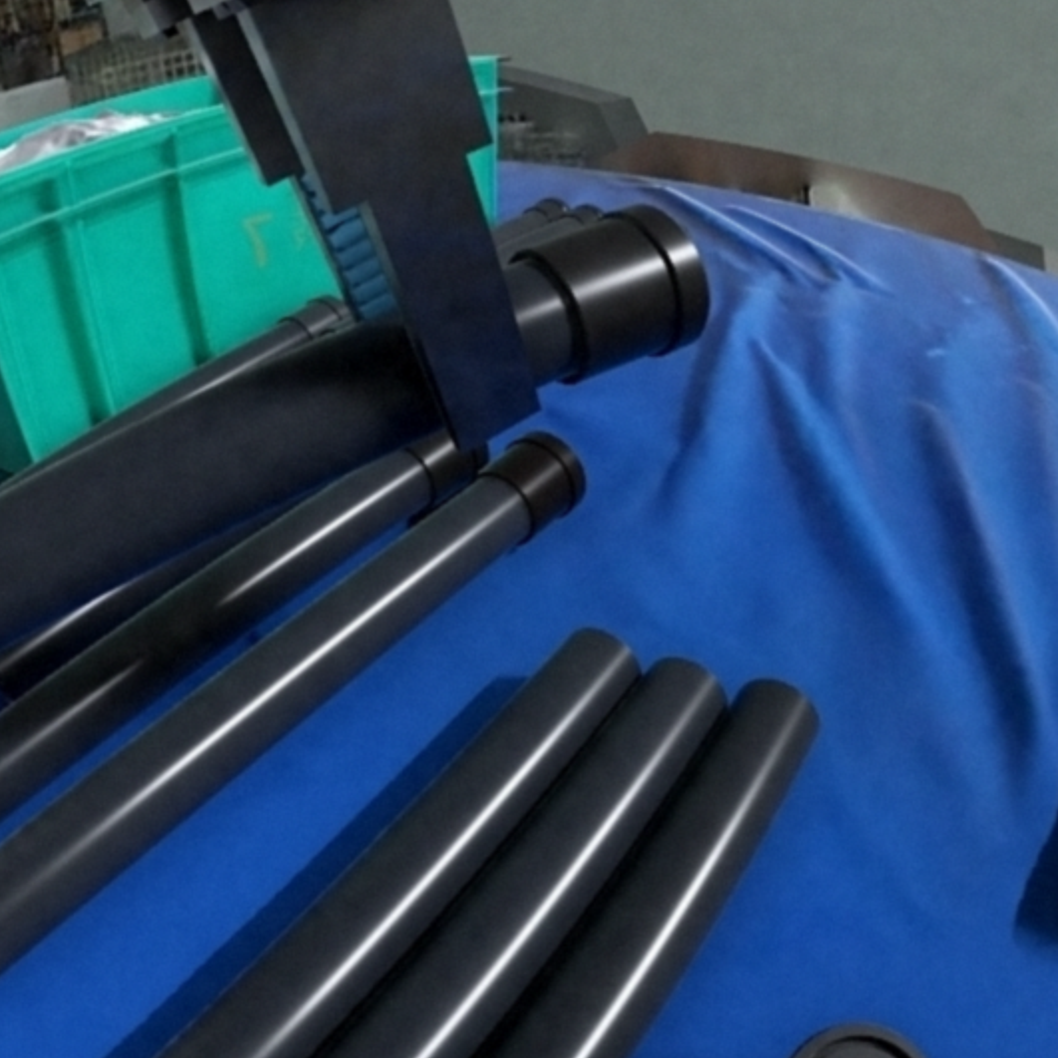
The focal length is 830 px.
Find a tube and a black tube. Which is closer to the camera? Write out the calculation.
Tube: pixel (148, 511), depth ≈ 12.8 cm
Black tube: pixel (10, 768), depth ≈ 19.9 cm
Depths: 12.8 < 19.9
Closer to the camera: tube
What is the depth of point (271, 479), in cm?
13.6
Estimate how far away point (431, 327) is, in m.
0.125
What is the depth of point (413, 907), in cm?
16.3
